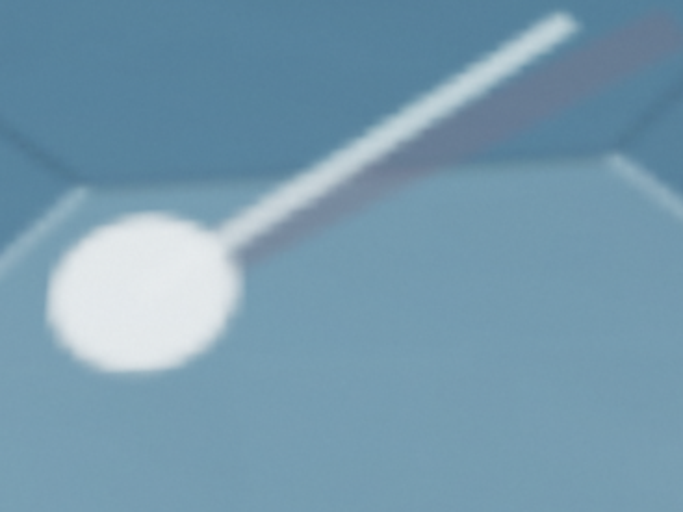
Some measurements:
Operator: For this image, determine the depth of the spot at (672, 119).
A) 126 millimeters
B) 64 millimeters
Robot: B
Operator: Tell me the distance from the viewpoint to the spot at (210, 206).
A) 36 millimeters
B) 61 millimeters
Robot: B
Operator: I'd like the distance from the camera to the spot at (25, 429).
A) 92 millimeters
B) 53 millimeters
Robot: B
